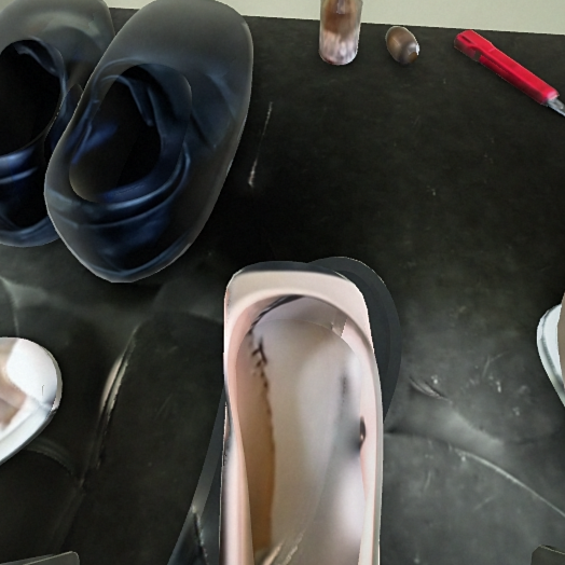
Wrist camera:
Operator: How far back from the lens is the pale pink slipper @ (329, 400)?
Robot: Approximately 190 mm.
Operator: Which has the larger depth value, the dark shoes @ (113, 150) or pixel (64, 214)?
Robot: The dark shoes @ (113, 150) is more distant.
Operator: For pixel (240, 497) and the small bottle @ (334, 0), whose distance to the camera is larger?
Robot: The small bottle @ (334, 0) is the farther one.
Operator: What's the range from the camera to pixel (60, 31)?
Robot: I'd say 299 mm.
Operator: What distance separates the red utility knife @ (508, 72) from the camera?
Robot: 330 mm, roughly.
Operator: Are the camera and pixel (226, 440) separated by more than 100 mm? Return a boolean.
Robot: true
Operator: Depth comparison between pixel (197, 526) and pixel (564, 377): which is farther?
Robot: Pixel (564, 377) is the farther one.
Operator: Estimate the true distance between the dark shoes @ (113, 150) and pixel (197, 526).
Robot: About 247 mm, straight-line.
